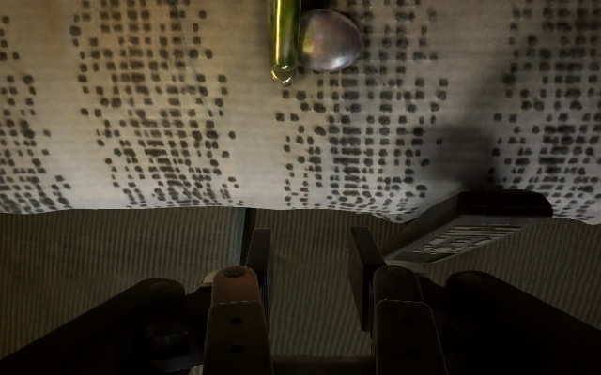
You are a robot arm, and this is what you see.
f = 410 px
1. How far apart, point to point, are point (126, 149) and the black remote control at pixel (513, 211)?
227 millimeters
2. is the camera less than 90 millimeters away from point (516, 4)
no
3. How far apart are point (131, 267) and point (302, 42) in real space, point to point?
315 millimeters
